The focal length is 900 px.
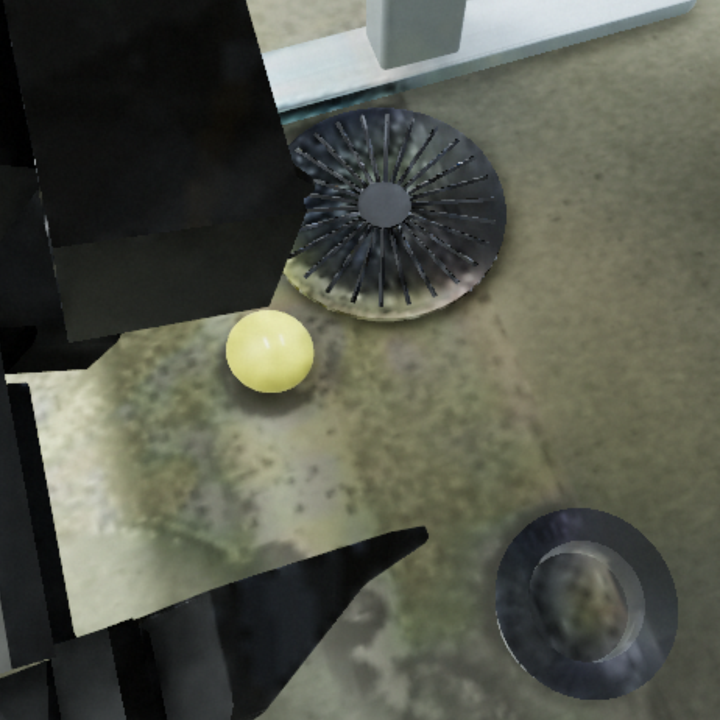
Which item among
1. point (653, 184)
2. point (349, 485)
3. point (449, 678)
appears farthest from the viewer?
point (653, 184)

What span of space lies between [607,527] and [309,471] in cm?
23.3

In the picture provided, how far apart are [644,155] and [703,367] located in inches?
8.58

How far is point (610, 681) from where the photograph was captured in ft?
2.062

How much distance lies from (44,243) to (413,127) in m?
0.717

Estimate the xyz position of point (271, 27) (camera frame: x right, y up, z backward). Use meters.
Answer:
(-0.088, 0.334, -0.896)

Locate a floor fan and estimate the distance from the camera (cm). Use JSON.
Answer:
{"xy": [432, 229], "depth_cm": 78.9}

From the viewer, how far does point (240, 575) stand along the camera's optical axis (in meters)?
0.697

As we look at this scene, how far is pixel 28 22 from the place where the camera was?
82 millimetres

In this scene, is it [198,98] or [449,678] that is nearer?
[198,98]

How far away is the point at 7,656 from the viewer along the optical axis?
12.3cm

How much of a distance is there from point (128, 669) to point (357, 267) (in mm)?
639

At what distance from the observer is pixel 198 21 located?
0.282 feet

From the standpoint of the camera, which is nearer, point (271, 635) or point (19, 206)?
point (19, 206)

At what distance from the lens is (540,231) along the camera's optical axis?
31.84 inches

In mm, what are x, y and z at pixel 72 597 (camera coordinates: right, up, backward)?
(-212, -175, -691)

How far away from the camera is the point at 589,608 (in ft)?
2.242

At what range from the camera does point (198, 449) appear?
73.3 centimetres
